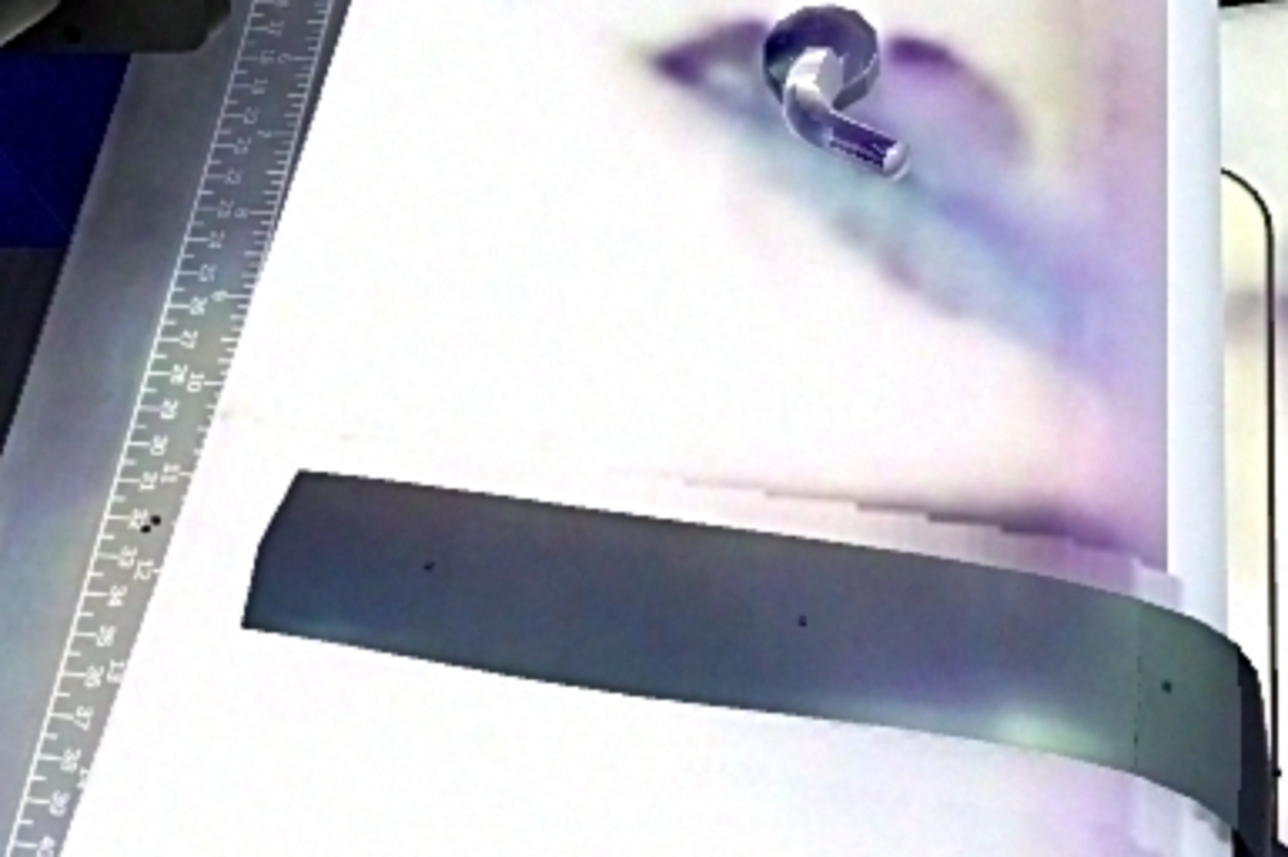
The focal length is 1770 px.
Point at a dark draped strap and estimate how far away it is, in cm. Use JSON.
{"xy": [1048, 661], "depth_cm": 13.7}
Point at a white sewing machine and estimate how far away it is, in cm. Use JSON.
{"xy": [925, 276], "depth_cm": 15.6}
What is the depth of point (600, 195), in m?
0.169
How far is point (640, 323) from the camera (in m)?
0.161
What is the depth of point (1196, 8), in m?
0.168
